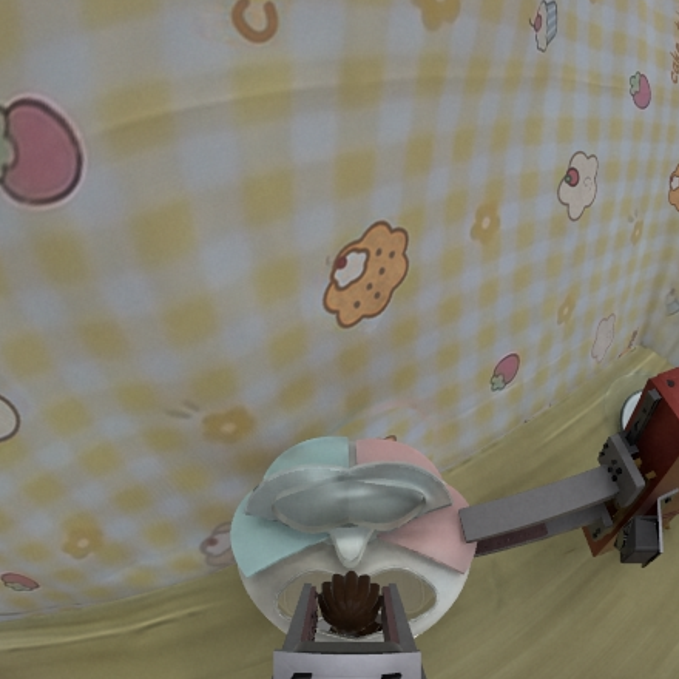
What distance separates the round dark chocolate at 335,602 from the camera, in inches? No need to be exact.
6 inches or so.
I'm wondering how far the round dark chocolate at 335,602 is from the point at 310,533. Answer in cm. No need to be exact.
They're about 5 centimetres apart.
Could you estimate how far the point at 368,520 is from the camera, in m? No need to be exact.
Maybe 0.20 metres.
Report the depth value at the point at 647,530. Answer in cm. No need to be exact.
Close to 16 centimetres.
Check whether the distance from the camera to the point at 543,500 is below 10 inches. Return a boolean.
true
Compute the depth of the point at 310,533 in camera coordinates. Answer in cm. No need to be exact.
The point at 310,533 sits about 19 centimetres away.
